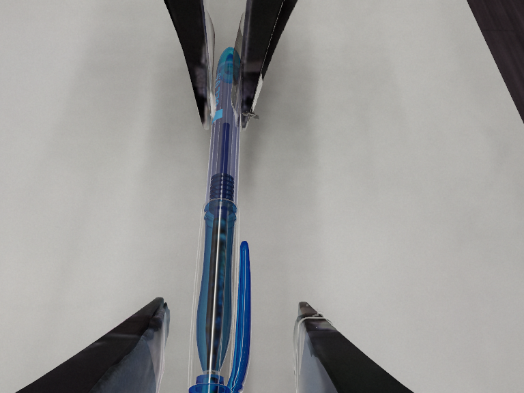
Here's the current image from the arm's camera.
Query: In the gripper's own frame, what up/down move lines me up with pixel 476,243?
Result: The TCP, moving up or down in gripper coordinates to center on pixel 476,243, needs to go 0.019 m down.
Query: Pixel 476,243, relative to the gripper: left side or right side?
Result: My answer: right.
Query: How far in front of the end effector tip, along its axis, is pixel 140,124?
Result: About 0.143 m, forward only.
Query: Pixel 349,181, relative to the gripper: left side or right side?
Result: For pixel 349,181, it's right.
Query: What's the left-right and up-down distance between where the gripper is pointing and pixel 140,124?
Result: 0.055 m to the left and 0.023 m up to line up with pixel 140,124.
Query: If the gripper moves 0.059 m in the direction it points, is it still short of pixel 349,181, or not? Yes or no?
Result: Yes.
